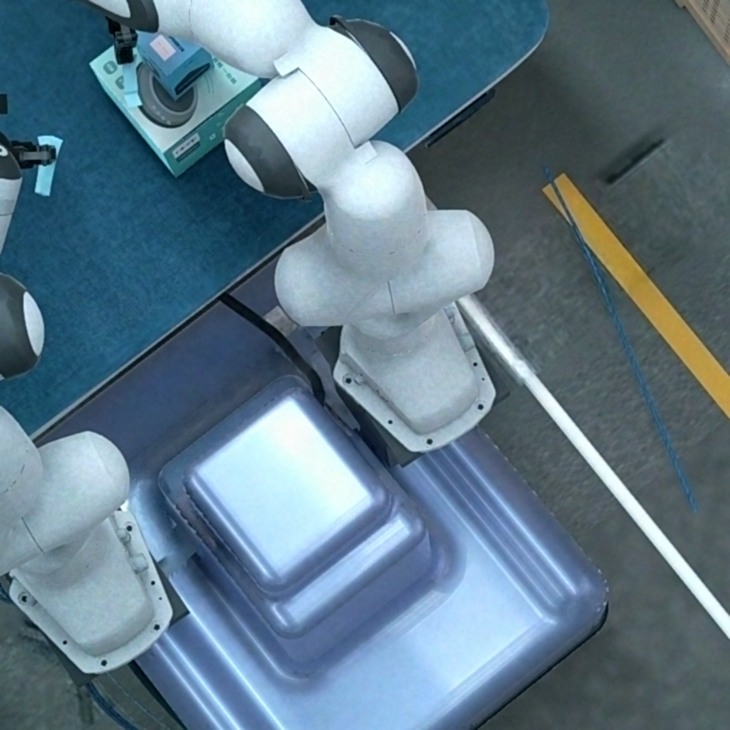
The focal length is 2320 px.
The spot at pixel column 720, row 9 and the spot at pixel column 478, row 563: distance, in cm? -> 103 cm.
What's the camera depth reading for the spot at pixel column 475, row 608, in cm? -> 332 cm.
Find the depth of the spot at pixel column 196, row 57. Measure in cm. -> 299 cm.
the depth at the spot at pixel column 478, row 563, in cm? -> 333 cm.
